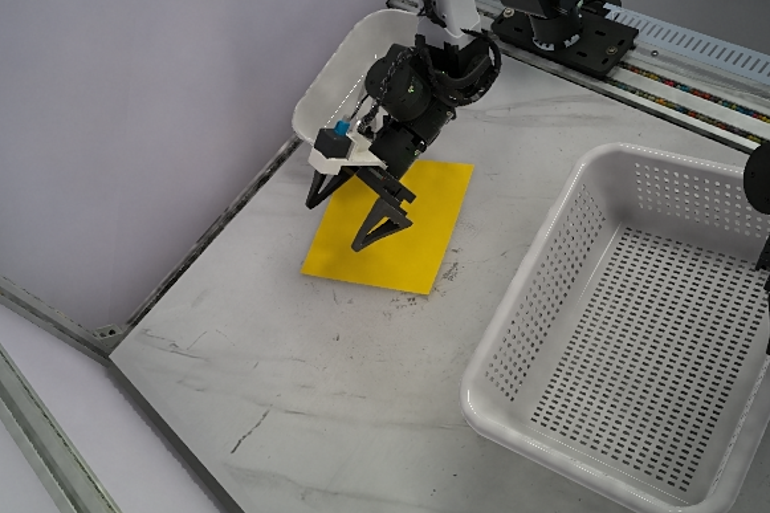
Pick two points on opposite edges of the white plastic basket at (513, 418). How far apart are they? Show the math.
Actual size ≈ 36.1 cm
Edge pixels: (576, 482), (733, 165)
Apparent size = √((733 − 576)² + (482 − 165)²) = 354 px
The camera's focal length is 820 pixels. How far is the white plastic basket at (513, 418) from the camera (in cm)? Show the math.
Depth = focal length × actual size ÷ apparent size = 820 × 36.1 ÷ 354 = 83.6 cm
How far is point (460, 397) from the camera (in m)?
0.845
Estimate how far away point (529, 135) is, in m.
1.104
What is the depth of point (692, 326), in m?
0.877
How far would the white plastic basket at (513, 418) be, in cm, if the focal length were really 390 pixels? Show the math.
Depth = focal length × actual size ÷ apparent size = 390 × 36.1 ÷ 354 = 39.8 cm
